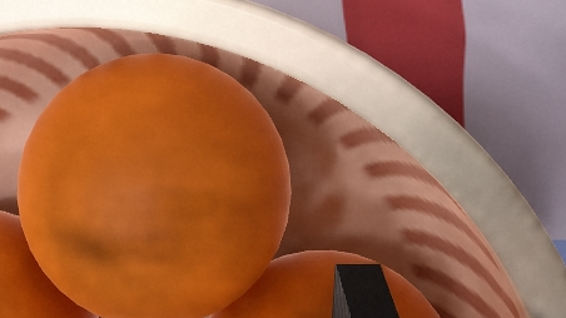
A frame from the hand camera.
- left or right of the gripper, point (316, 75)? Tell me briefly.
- To center on point (316, 75), the arm must translate right.
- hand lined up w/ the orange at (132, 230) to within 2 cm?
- Yes.
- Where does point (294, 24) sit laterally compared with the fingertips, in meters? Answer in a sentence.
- In the left-right direction, point (294, 24) is displaced from the claw by 0.023 m right.
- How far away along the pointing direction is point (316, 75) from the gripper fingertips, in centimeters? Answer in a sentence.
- The axial distance from the jaws to point (316, 75) is 0.9 cm.
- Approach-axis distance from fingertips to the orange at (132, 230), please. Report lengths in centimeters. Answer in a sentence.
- For the fingertips to be even with the orange at (132, 230), the arm must advance 2.6 cm.
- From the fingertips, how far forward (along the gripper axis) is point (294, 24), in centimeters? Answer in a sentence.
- The forward distance from the fingertips along the tool axis to point (294, 24) is 1.1 cm.
